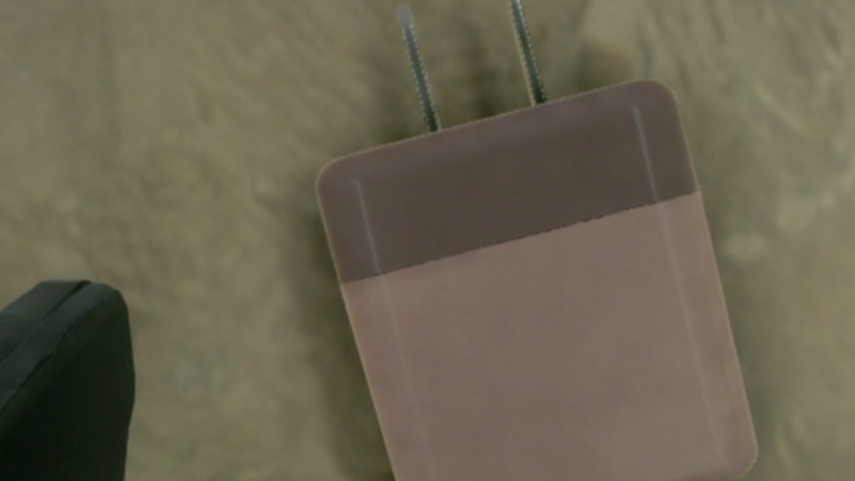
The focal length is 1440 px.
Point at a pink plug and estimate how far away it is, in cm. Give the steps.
Position in the image: (521, 278)
Edge pixels: (344, 297), (702, 207)
Size in the image = √((702 − 344)² + (297 − 207)²) = 369 px
Actual size ≈ 4.1 cm
Distance from the camera = focal length × actual size ÷ size in the image = 1440 × 4.1 ÷ 369 = 16.0 cm
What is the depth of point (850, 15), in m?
0.181
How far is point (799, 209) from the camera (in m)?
0.182
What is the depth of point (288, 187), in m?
0.184
